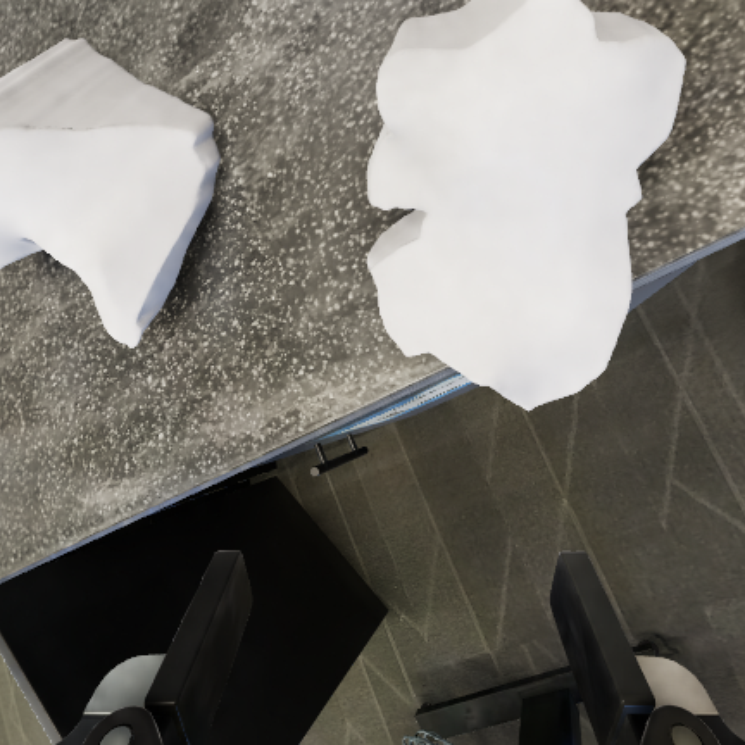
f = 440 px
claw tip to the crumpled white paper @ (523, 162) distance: 110 mm
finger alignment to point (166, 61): 128 mm left; 150 mm up
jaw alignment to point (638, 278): 90 mm right; 62 mm up
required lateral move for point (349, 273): Left
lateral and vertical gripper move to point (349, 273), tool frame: 24 mm left; 55 mm up
